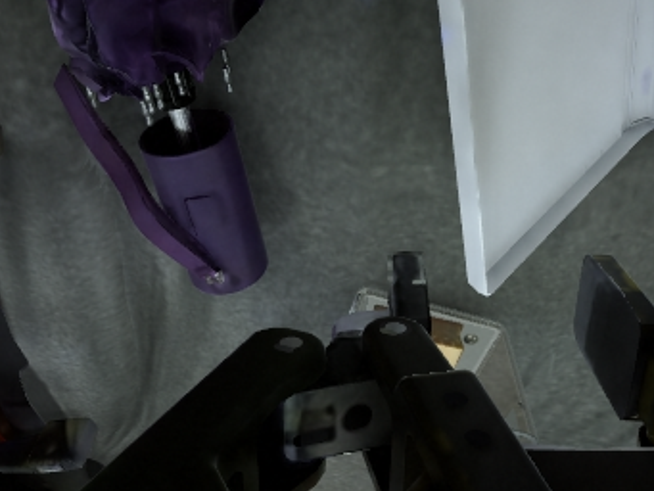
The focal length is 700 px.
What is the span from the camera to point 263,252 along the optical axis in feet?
1.061

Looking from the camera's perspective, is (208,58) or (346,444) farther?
(208,58)

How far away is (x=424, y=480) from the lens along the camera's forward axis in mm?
92

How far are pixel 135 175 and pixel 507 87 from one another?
161mm

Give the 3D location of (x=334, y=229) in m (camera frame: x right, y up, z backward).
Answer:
(0.004, 0.008, -0.344)

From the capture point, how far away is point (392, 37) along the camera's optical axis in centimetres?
27.7

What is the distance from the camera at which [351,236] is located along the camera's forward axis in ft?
1.131

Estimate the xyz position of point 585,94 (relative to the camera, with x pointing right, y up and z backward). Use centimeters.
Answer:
(9.1, 5.3, -24.6)

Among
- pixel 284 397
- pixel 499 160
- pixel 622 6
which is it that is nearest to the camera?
pixel 284 397

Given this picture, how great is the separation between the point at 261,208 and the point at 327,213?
32mm

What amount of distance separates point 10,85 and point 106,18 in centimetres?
9.8

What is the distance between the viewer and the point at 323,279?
1.210 feet

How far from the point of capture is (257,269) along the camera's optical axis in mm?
320

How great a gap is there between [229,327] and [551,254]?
182 mm

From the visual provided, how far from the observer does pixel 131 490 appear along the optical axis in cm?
8.6

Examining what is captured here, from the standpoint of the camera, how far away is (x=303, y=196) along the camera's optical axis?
13.10 inches
